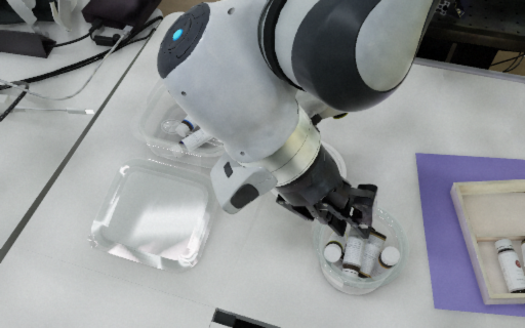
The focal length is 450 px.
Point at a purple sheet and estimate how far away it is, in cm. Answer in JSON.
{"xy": [435, 181], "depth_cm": 71.6}
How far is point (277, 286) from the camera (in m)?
0.629
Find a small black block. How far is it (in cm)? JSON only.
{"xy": [112, 42], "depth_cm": 91.6}
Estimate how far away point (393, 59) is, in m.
0.328
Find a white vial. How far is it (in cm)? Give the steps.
Position in the image: (508, 268)
Endpoints: (505, 248), (519, 292)
Apparent span = √((519 - 505)² + (292 - 248)²) = 46 px
Physical span ≈ 6.2 cm
Distance from the camera = focal length · physical span / apparent span = 450 · 6.2 / 46 = 60.7 cm
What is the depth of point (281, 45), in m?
0.368
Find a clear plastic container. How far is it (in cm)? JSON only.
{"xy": [360, 285], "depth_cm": 55.2}
